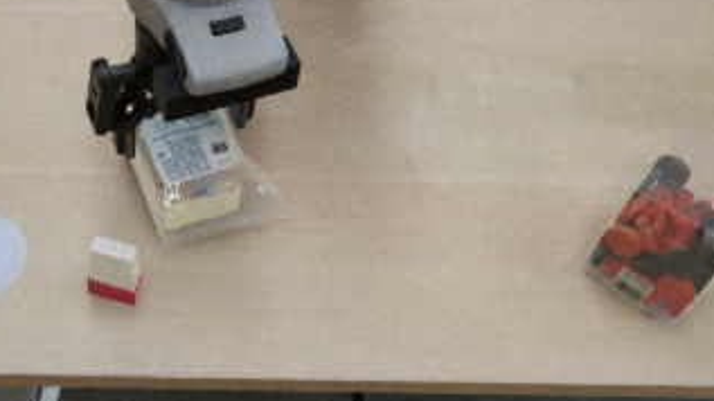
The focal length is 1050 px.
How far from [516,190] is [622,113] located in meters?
0.133

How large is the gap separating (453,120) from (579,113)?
111 millimetres

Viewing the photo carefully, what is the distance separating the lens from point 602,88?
981 mm

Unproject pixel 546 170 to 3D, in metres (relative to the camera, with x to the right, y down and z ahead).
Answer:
(0.154, -0.025, 0.922)

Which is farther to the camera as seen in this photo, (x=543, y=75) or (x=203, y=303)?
(x=543, y=75)

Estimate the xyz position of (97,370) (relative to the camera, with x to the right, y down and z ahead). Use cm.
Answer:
(-18.9, 12.6, 75.2)

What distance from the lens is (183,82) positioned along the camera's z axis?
634 mm

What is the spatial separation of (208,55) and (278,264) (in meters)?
0.250

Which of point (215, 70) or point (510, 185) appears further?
point (510, 185)

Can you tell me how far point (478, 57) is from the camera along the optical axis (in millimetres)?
978

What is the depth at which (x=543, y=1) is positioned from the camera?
1029 mm

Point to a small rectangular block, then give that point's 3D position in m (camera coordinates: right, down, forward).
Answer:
[120, 284], at (-0.175, 0.063, 0.764)

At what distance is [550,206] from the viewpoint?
2.962ft

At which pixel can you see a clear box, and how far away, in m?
[661,233], 0.795 m

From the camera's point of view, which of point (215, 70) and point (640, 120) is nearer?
point (215, 70)

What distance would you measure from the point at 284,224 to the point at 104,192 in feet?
0.489

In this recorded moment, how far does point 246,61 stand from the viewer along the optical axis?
626 millimetres

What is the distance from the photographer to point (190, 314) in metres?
0.791

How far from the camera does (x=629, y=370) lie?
833 mm
